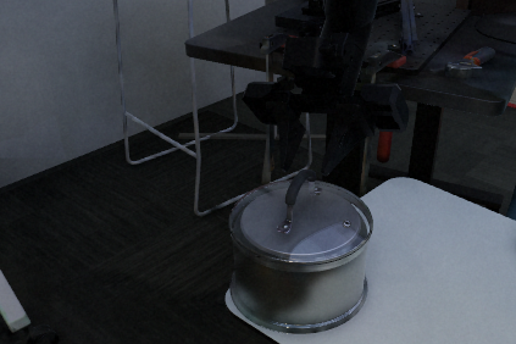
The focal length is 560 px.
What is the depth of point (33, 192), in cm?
203.2
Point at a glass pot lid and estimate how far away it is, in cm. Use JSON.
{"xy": [284, 232], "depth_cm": 60.1}
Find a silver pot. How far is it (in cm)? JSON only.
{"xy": [340, 289], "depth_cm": 62.3}
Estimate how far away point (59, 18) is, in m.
1.987
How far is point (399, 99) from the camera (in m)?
0.580
